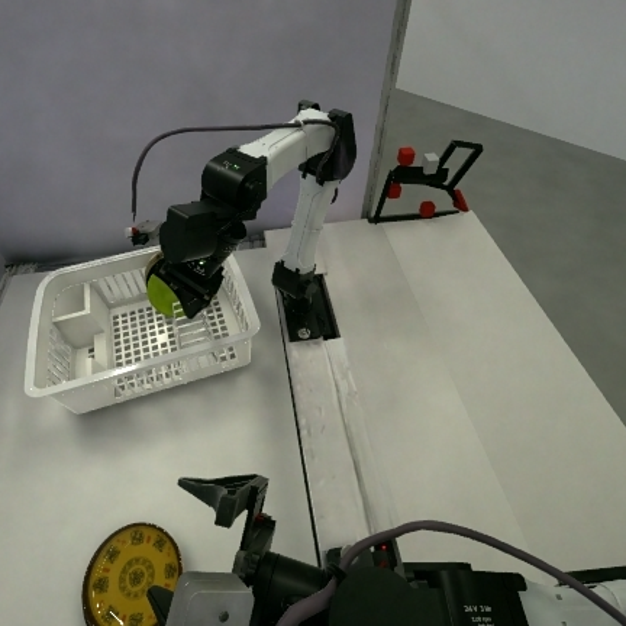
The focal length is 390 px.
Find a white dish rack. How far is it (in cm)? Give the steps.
Position in the image: (65, 296)
Edge pixels: (113, 256), (152, 392)
Apparent size = sqrt((152 - 113)^2 + (392 - 256)^2) = 141 px
Real size: about 31.9 cm
Depth = focal length * real size / apparent size = 390 * 31.9 / 141 = 88.2 cm
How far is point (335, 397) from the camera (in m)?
0.806
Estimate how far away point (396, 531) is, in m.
0.288
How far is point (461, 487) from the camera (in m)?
0.684
